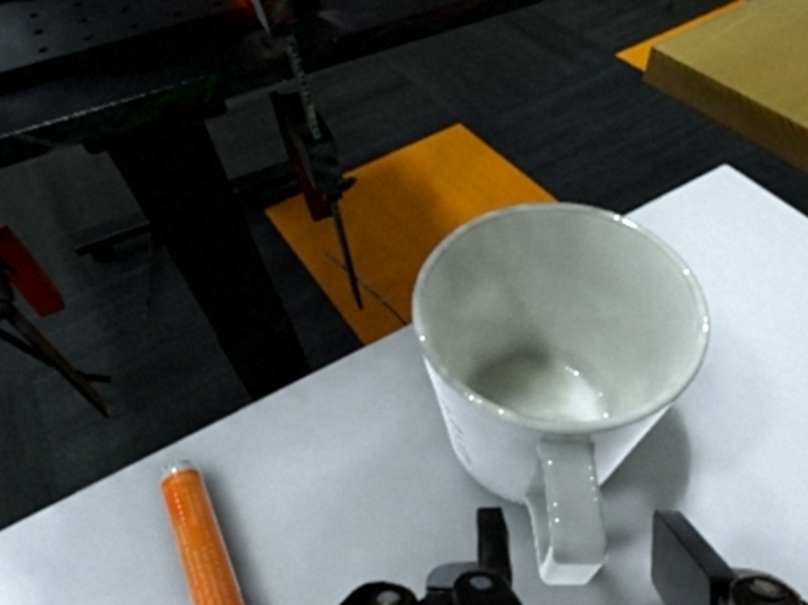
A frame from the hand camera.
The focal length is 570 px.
Measured along its longest side, the white mug at (x=583, y=340) is about four inches.
The camera's distance to the white mug at (x=583, y=340) comes out to ten inches.
In reality, the white mug at (x=583, y=340) is three inches wide.
